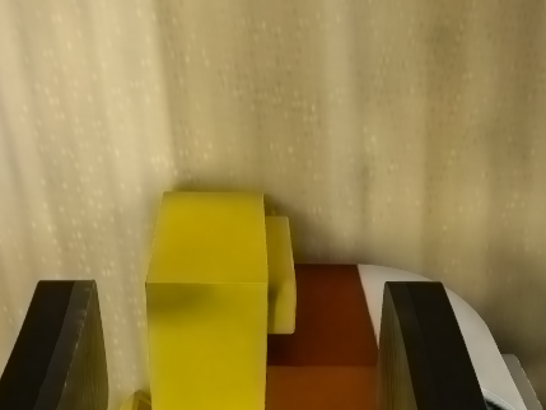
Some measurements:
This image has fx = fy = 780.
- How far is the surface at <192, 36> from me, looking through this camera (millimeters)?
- 136 mm or so.
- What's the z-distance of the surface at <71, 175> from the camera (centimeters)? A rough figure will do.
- Roughly 15 cm.
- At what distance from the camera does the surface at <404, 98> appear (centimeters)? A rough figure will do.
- Estimated at 14 cm.
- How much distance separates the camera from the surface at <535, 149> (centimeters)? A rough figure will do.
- The camera is 15 cm from the surface at <535, 149>.
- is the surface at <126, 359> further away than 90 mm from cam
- yes
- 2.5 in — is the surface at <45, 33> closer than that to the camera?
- no
